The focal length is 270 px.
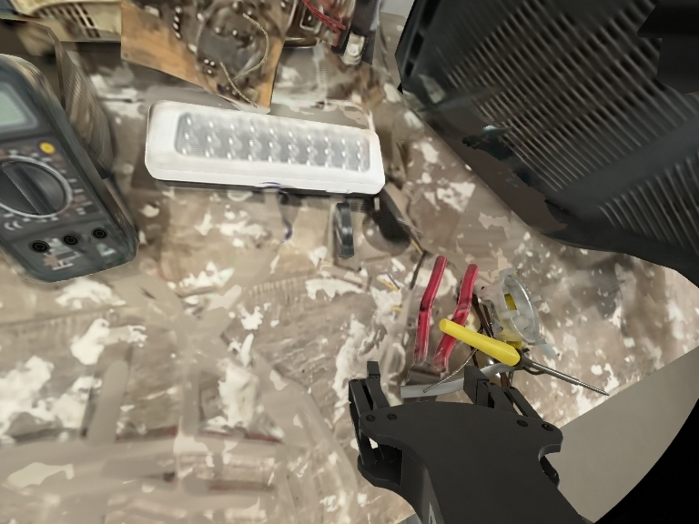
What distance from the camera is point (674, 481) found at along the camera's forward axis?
0.034 ft

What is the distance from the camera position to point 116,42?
0.984 ft

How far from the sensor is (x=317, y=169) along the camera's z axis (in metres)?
0.30

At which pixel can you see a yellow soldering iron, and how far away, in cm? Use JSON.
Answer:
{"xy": [502, 352], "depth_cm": 29.5}

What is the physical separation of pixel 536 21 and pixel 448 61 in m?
0.10

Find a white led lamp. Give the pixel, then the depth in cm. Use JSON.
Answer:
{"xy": [203, 143], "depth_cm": 27.1}

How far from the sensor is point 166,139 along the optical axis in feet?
0.85

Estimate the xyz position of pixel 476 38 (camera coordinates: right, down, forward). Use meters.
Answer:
(0.137, -0.242, 0.292)

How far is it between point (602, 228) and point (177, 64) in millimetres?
534

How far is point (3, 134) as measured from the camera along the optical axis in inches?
6.74

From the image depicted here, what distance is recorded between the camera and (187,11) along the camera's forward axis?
0.26 meters

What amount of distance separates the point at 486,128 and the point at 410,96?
11.5cm

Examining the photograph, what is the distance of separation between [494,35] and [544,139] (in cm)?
12.8

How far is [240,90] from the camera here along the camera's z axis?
1.036 ft

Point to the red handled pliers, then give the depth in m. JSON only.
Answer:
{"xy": [427, 370], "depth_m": 0.299}

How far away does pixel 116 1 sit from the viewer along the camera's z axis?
265mm

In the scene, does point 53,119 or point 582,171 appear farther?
point 582,171

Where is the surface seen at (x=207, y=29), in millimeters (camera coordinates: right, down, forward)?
(-143, -233, 271)

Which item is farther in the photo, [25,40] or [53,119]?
[25,40]

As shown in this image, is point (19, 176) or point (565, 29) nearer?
point (19, 176)
